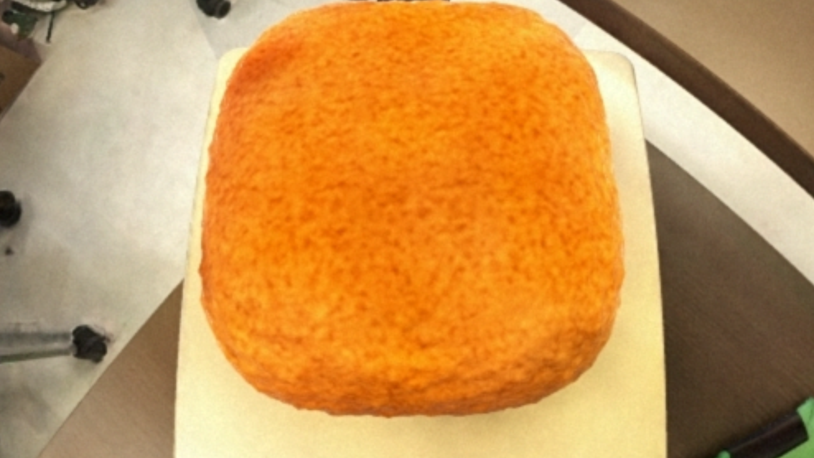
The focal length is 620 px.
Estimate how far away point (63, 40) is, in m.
1.178
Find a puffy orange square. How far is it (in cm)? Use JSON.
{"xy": [468, 218], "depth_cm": 11.6}
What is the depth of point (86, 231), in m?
1.064
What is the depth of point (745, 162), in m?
1.098
